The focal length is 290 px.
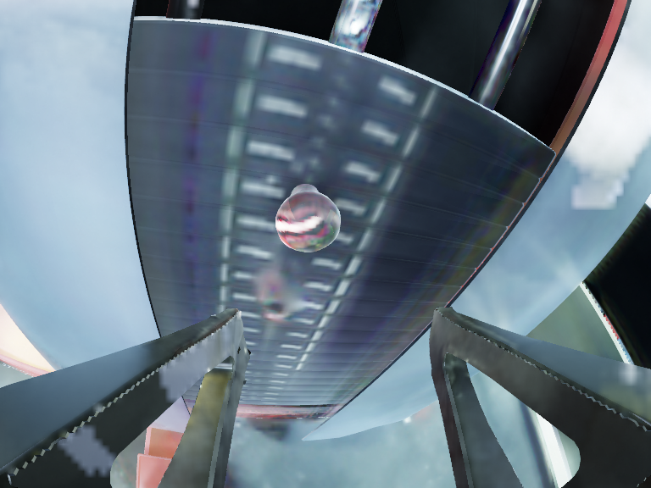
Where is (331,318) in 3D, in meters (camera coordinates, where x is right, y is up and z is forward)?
(0.004, -0.058, 0.224)

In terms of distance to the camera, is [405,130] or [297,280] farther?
[297,280]

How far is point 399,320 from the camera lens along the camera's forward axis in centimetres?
24.2

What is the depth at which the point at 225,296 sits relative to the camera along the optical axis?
189 millimetres

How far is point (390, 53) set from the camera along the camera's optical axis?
0.658 ft

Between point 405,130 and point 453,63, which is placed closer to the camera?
point 405,130

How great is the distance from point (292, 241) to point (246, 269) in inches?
2.53

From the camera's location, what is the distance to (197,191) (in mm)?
133

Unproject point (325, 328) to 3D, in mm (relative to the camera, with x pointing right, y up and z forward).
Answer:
(0, -68, 233)

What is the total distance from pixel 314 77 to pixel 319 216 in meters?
0.057

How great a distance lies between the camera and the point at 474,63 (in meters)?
0.207

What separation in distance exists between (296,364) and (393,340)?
9.9 centimetres

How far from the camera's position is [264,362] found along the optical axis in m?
0.264

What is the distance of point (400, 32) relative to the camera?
7.41 inches

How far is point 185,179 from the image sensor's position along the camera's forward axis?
128 mm

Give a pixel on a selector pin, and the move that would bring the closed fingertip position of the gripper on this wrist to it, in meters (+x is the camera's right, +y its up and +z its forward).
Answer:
(317, 227), offset (-0.007, 0.031, 0.039)

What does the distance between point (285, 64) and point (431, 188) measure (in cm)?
9.8

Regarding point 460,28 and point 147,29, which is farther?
point 460,28
